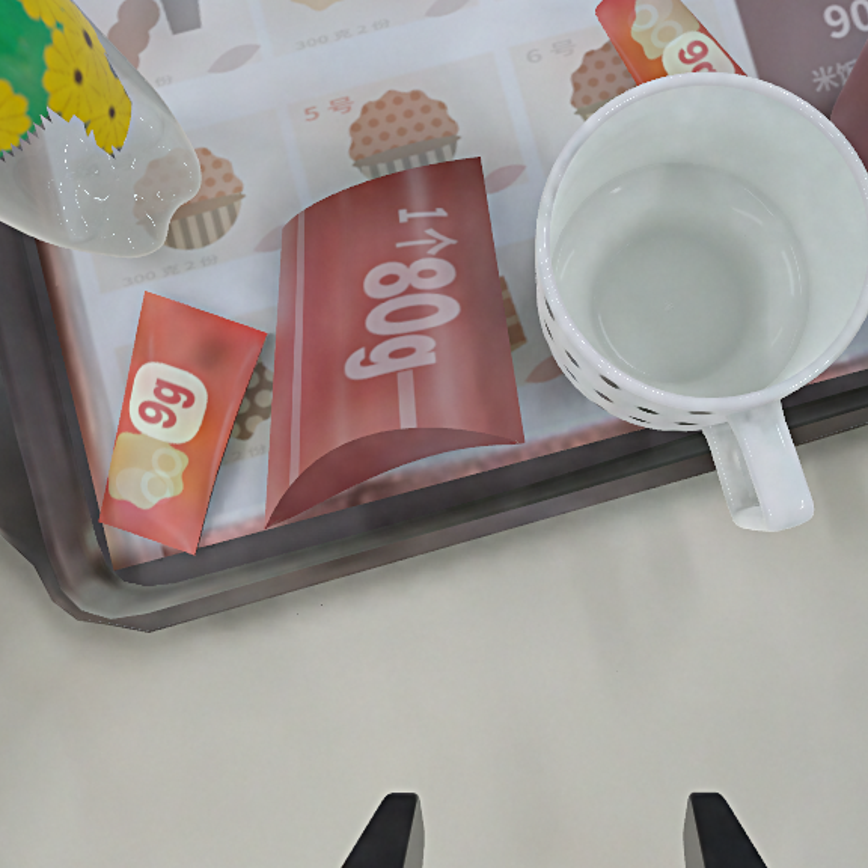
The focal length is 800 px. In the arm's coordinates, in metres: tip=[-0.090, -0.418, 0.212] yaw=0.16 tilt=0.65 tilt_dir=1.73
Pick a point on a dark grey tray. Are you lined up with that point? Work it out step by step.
Dark grey tray: pixel (55, 520)
Where the gripper would land if it went straight down: (553, 611)
Error right in the picture: about -0.170 m
Error up in the picture: about 0.032 m
Picture right, in the arm's axes = (cos(yaw), sin(yaw)) = (cos(0.16), sin(0.16)) = (0.987, 0.159)
Picture up, in the arm's axes = (-sin(yaw), cos(yaw)) = (-0.159, 0.987)
Move = error right * picture right + error up * picture up = -0.170 * (0.987, 0.159) + 0.032 * (-0.159, 0.987) = (-0.173, 0.005) m
Target = tip + move = (-0.090, -0.418) + (-0.173, 0.005) = (-0.263, -0.413) m
Length of the move = sqrt((-0.173)^2 + 0.005^2) = 0.173 m
Lined up (within 0.02 m)? 0.173 >= 0.02, so no
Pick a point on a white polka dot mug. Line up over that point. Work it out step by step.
White polka dot mug: pixel (645, 308)
Where the gripper would land if it went straight down: (553, 611)
Error right in the picture: about 0.032 m
Error up in the picture: about 0.107 m
Picture right, in the arm's axes = (cos(yaw), sin(yaw)) = (cos(0.16), sin(0.16)) = (0.987, 0.159)
Picture up, in the arm's axes = (-sin(yaw), cos(yaw)) = (-0.159, 0.987)
Move = error right * picture right + error up * picture up = 0.032 * (0.987, 0.159) + 0.107 * (-0.159, 0.987) = (0.015, 0.111) m
Target = tip + move = (-0.090, -0.418) + (0.015, 0.111) = (-0.075, -0.307) m
Length of the move = sqrt(0.015^2 + 0.111^2) = 0.112 m
Lined up already (within 0.02 m)? 0.112 >= 0.02, so no
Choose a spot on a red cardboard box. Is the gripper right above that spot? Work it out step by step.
Red cardboard box: pixel (345, 362)
Where the gripper would land if it went straight down: (553, 611)
Error right in the picture: about -0.063 m
Error up in the picture: about 0.081 m
Picture right, in the arm's axes = (cos(yaw), sin(yaw)) = (cos(0.16), sin(0.16)) = (0.987, 0.159)
Picture up, in the arm's axes = (-sin(yaw), cos(yaw)) = (-0.159, 0.987)
Move = error right * picture right + error up * picture up = -0.063 * (0.987, 0.159) + 0.081 * (-0.159, 0.987) = (-0.075, 0.070) m
Target = tip + move = (-0.090, -0.418) + (-0.075, 0.070) = (-0.165, -0.348) m
Length of the move = sqrt((-0.075)^2 + 0.070^2) = 0.103 m
Lined up (within 0.02 m)? 0.103 >= 0.02, so no
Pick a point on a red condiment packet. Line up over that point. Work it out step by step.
Red condiment packet: pixel (181, 345)
Where the gripper would land if it went straight down: (553, 611)
Error right in the picture: about -0.131 m
Error up in the picture: about 0.094 m
Picture right, in the arm's axes = (cos(yaw), sin(yaw)) = (cos(0.16), sin(0.16)) = (0.987, 0.159)
Picture up, in the arm's axes = (-sin(yaw), cos(yaw)) = (-0.159, 0.987)
Move = error right * picture right + error up * picture up = -0.131 * (0.987, 0.159) + 0.094 * (-0.159, 0.987) = (-0.144, 0.072) m
Target = tip + move = (-0.090, -0.418) + (-0.144, 0.072) = (-0.234, -0.346) m
Length of the move = sqrt((-0.144)^2 + 0.072^2) = 0.161 m
Lined up already (within 0.02 m)? 0.161 >= 0.02, so no
